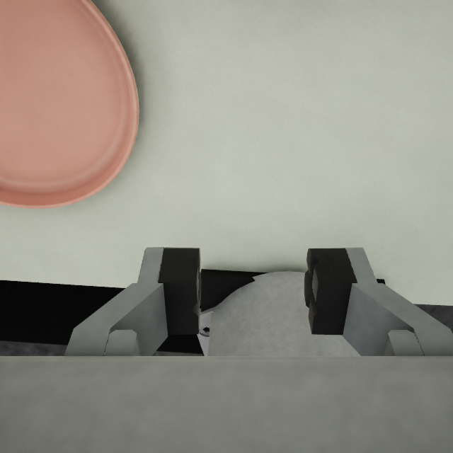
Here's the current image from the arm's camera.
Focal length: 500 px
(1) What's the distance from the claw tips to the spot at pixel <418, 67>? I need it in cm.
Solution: 26.0
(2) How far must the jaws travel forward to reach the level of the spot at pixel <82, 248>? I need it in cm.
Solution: 26.6
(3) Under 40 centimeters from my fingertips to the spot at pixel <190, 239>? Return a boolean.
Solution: true
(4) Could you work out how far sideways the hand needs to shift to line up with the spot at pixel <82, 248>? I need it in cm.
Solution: 14.2 to the left
